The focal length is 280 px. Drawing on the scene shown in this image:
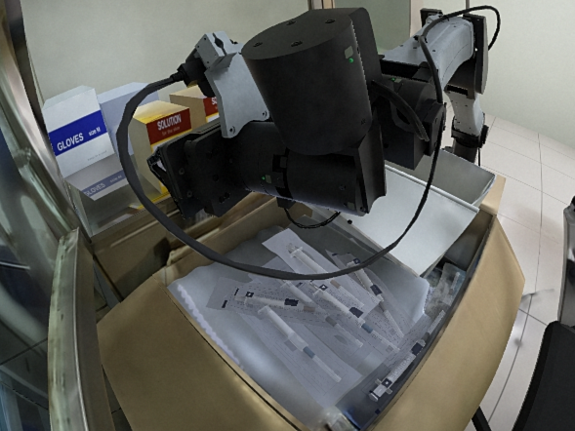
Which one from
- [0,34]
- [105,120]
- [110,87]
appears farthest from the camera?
[110,87]

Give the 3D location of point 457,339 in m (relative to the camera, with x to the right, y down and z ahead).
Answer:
(0.178, 0.129, 0.238)

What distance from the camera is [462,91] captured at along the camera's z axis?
1.175 ft

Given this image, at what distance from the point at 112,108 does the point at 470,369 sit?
1.940 ft

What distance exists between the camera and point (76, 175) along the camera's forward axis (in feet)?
0.997

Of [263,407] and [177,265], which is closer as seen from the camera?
[263,407]

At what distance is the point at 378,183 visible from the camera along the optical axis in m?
0.178

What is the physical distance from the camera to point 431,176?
19.6 centimetres

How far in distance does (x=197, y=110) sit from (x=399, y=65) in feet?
0.790

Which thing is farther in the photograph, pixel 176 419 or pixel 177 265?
pixel 177 265

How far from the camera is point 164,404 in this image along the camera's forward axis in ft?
0.691

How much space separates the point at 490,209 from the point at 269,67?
406mm

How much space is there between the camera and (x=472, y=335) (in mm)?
248

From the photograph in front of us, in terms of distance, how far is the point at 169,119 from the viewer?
0.268 metres

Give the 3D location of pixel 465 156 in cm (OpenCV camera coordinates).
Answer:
(42.6, -13.1, 57.2)

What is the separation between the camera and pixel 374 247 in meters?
0.247

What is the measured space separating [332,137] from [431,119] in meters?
0.086

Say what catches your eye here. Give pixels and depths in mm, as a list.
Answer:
- glove box (109, 178): 325 mm
